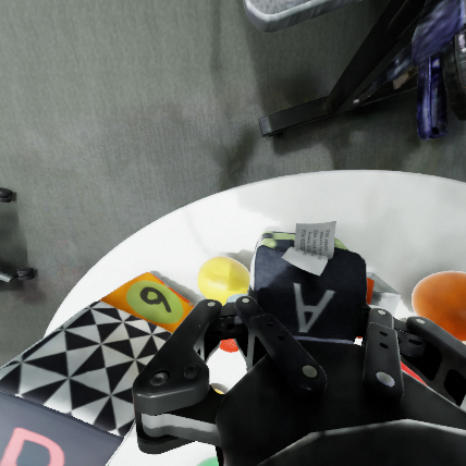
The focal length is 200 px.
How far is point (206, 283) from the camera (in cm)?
20.1
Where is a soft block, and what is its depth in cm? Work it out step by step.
Position in the image: (56, 453)
Edges: (12, 360), (124, 444)
Span in the image = √((124 − 12)² + (444 − 360)²) = 140 px
Real span ≈ 7.7 cm
Depth = focal length × real span ÷ span in the image = 200 × 7.7 ÷ 140 = 11.0 cm
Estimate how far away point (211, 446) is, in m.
0.346
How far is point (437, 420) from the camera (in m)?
0.062
